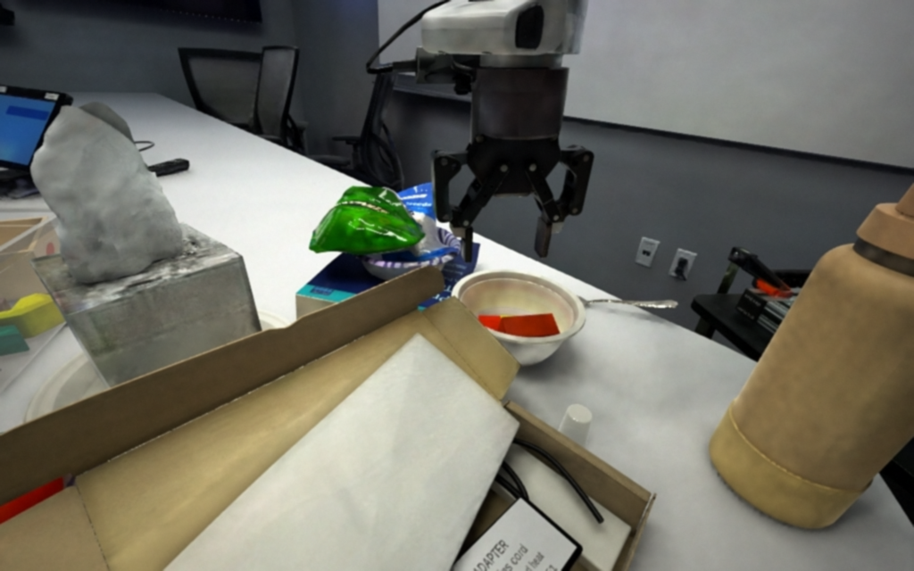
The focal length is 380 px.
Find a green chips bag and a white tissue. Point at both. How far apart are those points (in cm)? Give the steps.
Green chips bag: pixel (360, 225), depth ≈ 45.6 cm
White tissue: pixel (84, 167), depth ≈ 25.8 cm
Gap in the image plane ≈ 13.6 cm
Depth gap = 45.6 - 25.8 = 19.8 cm
Straight-line distance = √(gap in the image plane² + depth gap²) = √(13.6² + 19.8²) = 24.0 cm
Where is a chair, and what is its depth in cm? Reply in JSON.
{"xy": [285, 132], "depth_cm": 192.9}
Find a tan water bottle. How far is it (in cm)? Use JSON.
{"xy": [812, 432], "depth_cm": 26.4}
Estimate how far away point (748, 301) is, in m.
0.56
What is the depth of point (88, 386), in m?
0.36
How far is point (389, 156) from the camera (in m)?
2.07
